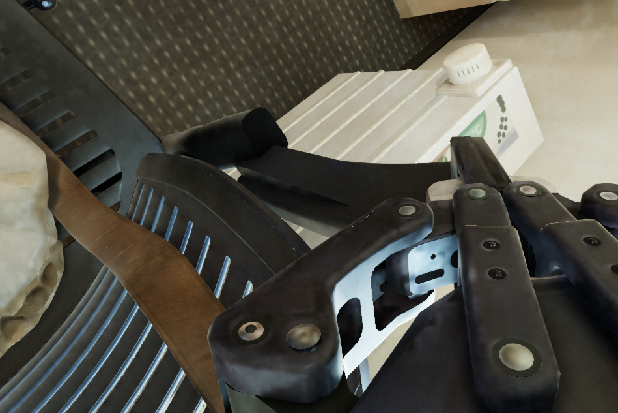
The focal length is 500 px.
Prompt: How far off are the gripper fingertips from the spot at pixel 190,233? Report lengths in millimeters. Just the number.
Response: 221

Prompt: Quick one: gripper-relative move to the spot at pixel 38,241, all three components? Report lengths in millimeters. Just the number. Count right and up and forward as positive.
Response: -306, -166, 210

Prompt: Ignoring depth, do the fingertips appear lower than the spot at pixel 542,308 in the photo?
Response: no

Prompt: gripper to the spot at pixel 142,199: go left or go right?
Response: left

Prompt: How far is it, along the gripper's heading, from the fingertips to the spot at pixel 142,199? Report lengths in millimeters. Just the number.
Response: 193

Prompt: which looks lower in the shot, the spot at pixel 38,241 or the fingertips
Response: the spot at pixel 38,241

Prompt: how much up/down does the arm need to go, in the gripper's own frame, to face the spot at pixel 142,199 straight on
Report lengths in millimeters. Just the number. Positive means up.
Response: -119

